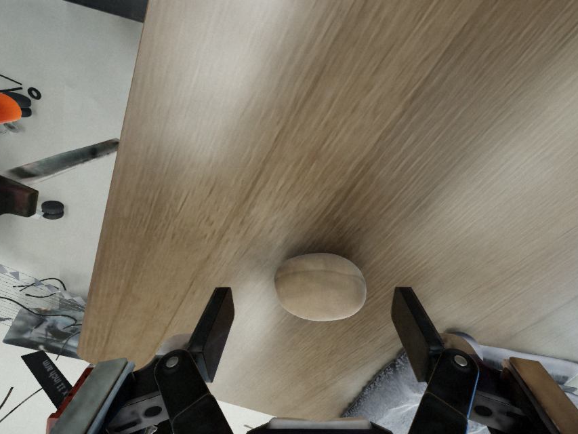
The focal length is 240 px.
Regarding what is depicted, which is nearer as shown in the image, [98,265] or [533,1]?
[533,1]

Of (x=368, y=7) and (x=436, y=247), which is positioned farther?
(x=436, y=247)

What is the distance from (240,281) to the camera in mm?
167

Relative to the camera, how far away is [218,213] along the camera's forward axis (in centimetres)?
14.1

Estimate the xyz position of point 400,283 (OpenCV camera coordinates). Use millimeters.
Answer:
(76, 45, 158)

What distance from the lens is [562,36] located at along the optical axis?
0.086 metres

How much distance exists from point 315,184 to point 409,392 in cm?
18.1

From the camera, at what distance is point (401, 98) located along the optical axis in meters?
0.102

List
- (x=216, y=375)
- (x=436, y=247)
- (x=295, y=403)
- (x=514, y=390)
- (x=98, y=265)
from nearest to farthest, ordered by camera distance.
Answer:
(x=514, y=390), (x=436, y=247), (x=98, y=265), (x=216, y=375), (x=295, y=403)

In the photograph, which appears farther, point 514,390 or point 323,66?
point 323,66

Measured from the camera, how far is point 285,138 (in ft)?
0.379

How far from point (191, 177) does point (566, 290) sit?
0.249m

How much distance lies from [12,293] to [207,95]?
1916 millimetres

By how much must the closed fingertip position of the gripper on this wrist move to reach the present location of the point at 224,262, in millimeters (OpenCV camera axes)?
(-55, -10, 16)

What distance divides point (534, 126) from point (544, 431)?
117 mm

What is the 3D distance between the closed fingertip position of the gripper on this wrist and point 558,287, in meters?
0.167

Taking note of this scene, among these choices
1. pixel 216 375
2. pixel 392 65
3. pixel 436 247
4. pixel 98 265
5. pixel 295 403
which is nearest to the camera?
pixel 392 65

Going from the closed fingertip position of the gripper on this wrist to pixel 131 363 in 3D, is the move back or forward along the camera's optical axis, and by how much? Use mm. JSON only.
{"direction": "back", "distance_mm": 56}

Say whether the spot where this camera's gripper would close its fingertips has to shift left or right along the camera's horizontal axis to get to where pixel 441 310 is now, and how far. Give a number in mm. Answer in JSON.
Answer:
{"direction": "right", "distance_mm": 97}

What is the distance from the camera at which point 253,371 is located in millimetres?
227

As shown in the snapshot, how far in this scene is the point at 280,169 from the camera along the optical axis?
4.88 inches

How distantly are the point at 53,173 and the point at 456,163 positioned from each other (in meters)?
0.279

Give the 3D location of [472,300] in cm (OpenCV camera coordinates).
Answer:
(12.9, 5.8, 16.1)

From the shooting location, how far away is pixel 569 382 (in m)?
0.205

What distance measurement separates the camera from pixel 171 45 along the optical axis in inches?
3.97

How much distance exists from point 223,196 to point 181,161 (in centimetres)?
2.6

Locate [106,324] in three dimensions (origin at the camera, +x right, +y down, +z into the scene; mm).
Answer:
(-145, 86, 203)
